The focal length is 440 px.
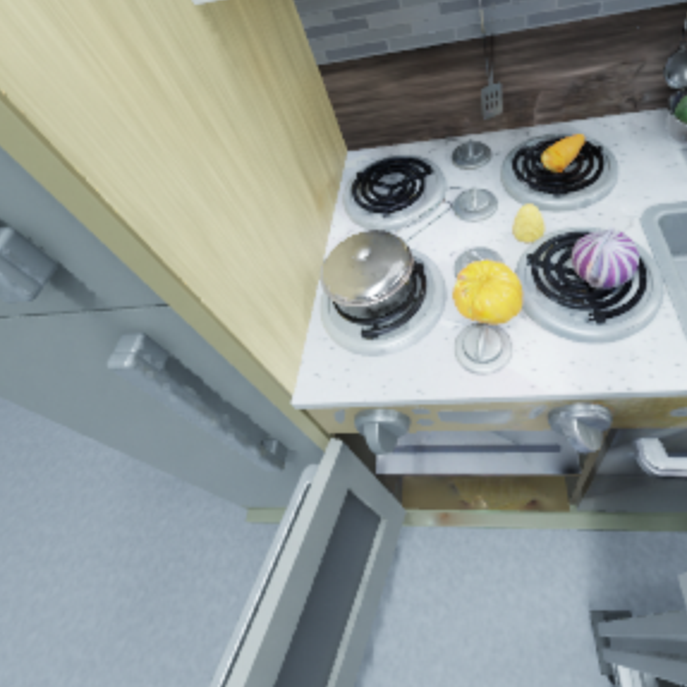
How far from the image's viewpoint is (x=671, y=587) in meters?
0.692

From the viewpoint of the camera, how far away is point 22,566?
1.121 m

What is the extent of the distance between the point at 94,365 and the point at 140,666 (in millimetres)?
727

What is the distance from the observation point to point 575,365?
1.186 feet

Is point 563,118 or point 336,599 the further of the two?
point 336,599

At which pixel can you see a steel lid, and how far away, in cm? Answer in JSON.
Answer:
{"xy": [355, 271], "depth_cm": 41.2}

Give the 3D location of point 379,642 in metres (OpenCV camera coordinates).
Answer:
(0.087, 0.454, 0.816)

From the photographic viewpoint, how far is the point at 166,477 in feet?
3.627

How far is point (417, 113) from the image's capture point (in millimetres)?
536

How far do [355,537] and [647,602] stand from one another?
47.9cm

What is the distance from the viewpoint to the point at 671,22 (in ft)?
1.234

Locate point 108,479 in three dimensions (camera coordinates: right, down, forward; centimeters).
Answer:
(-47.7, 25.8, 115.4)

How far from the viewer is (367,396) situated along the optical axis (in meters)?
0.417

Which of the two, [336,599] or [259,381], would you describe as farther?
[336,599]

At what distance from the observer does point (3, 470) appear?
50.00 inches

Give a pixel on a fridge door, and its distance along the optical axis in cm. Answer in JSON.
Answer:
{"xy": [51, 367], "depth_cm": 45.1}

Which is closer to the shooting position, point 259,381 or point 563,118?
point 259,381

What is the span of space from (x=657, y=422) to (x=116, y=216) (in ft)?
1.535

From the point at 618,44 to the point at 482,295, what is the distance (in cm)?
35.9
